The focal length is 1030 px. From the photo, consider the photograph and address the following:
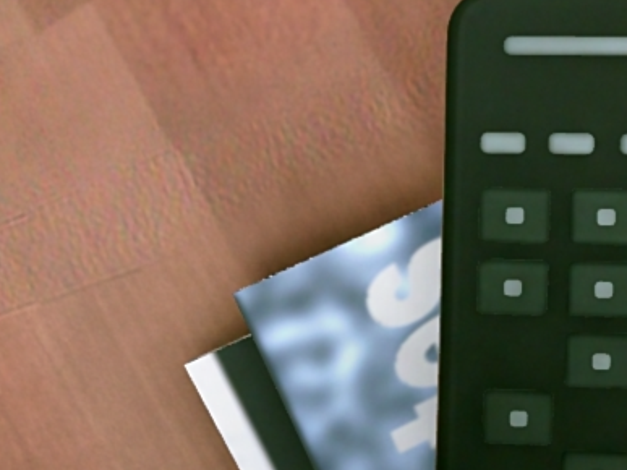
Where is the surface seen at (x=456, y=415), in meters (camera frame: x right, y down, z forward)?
(0.020, 0.025, 0.141)

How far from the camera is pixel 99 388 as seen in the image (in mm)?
211

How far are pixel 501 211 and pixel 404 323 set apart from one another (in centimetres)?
5.7

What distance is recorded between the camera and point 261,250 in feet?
0.67

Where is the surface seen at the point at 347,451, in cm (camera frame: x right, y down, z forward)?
(0.6, 4.1, 19.3)

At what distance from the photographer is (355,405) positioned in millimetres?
192

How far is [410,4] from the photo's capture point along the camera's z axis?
198mm

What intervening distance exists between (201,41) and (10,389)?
0.266 feet

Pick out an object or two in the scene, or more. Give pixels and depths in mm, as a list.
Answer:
- black remote control [577, 352]: 137 mm

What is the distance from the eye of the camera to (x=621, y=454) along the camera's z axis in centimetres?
13.8

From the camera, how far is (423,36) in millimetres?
199

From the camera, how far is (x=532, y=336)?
0.14 metres

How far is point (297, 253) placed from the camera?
8.04 inches

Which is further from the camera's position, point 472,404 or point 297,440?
point 297,440

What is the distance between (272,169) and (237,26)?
2.9cm

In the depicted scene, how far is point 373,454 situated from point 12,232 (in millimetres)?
85
